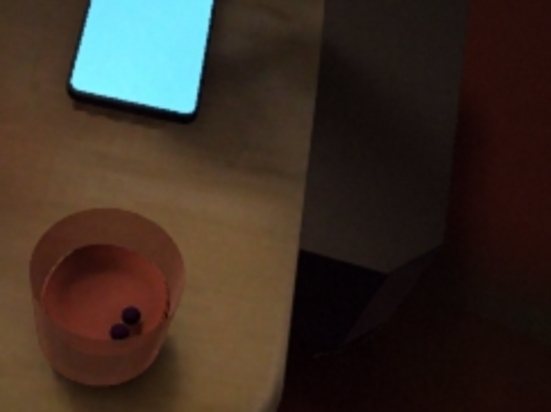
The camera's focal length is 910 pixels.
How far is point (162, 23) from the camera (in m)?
0.548
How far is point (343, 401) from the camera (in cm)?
121.8
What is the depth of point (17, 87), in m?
0.506
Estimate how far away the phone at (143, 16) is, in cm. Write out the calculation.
Real span ≈ 7.4 cm
Edge pixels: (86, 2), (210, 33)
Span in pixels = √((210 − 86)² + (33 − 2)²) = 128 px
Distance from the camera = focal length × real span ÷ span in pixels = 910 × 7.4 ÷ 128 = 52.6 cm
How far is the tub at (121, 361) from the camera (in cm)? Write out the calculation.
Real span ≈ 8.4 cm
Edge pixels: (107, 208), (107, 384)
Span in pixels = 384 − 208 = 176 px
Distance from the camera = focal length × real span ÷ span in pixels = 910 × 8.4 ÷ 176 = 43.4 cm
